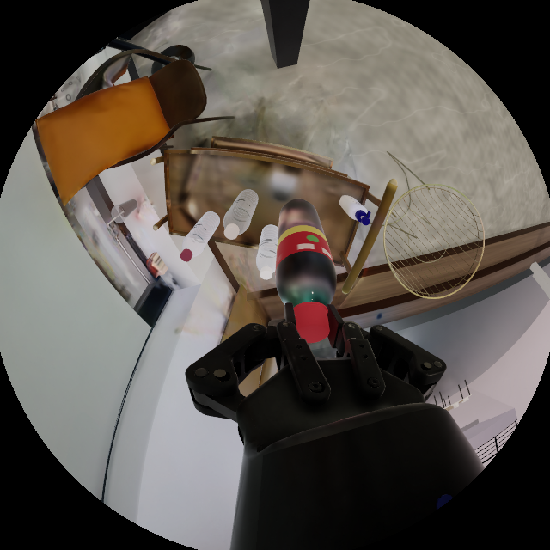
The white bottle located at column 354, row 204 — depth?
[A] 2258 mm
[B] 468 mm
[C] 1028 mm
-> [B] 468 mm
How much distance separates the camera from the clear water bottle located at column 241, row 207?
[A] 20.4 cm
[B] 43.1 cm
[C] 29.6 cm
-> [B] 43.1 cm
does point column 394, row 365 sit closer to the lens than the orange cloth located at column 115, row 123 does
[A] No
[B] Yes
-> [B] Yes
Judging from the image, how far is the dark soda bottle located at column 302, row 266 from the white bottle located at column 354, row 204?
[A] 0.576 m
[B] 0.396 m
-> [B] 0.396 m
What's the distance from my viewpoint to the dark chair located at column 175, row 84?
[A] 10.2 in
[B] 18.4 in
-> [B] 18.4 in
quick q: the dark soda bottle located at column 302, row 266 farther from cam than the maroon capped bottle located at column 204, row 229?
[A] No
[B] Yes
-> [A] No
